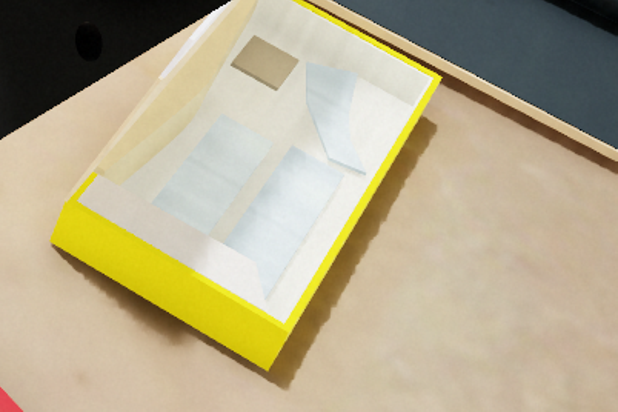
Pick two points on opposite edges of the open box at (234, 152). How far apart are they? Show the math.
True size ≈ 5.8 cm
Edges: (143, 97), (354, 224)
Apparent size = √((354 - 143)² + (224 - 97)²) = 246 px
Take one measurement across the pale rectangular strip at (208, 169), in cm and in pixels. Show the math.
True size ≈ 1.5 cm
Edges: (187, 155), (238, 191)
Apparent size = √((238 - 187)² + (191 - 155)²) = 62 px
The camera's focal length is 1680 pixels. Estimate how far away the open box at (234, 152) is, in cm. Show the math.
Distance from the camera = focal length × true size / apparent size = 1680 × 5.8 / 246 = 39.6 cm
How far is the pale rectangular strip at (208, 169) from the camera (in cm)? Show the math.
Distance from the camera = focal length × true size / apparent size = 1680 × 1.5 / 62 = 40.6 cm
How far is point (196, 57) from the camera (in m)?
0.42
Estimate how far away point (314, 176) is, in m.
0.41
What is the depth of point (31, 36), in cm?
16.1
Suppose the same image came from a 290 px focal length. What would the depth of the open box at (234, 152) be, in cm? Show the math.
Distance from the camera = focal length × true size / apparent size = 290 × 5.8 / 246 = 6.8 cm
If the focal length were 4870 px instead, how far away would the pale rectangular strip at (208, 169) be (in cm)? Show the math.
Distance from the camera = focal length × true size / apparent size = 4870 × 1.5 / 62 = 117.8 cm
